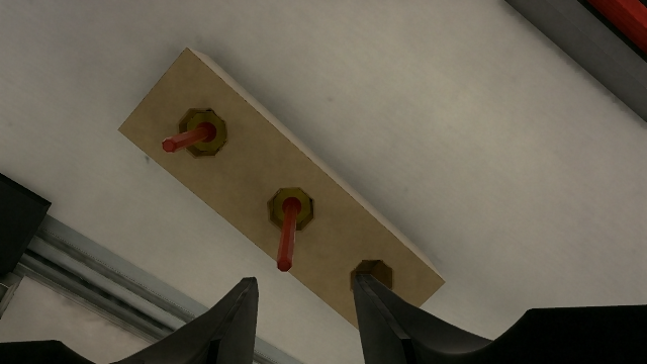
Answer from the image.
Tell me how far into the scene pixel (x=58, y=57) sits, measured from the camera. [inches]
Roughly 9.4 inches
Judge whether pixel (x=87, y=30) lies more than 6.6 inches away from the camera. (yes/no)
Yes
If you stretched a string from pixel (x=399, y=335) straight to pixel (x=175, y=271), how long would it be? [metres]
Roughly 0.221 metres
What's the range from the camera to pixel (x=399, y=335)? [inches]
Roughly 3.4 inches
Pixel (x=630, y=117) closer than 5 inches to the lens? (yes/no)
No
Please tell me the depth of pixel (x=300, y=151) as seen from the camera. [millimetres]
Roughly 213 millimetres
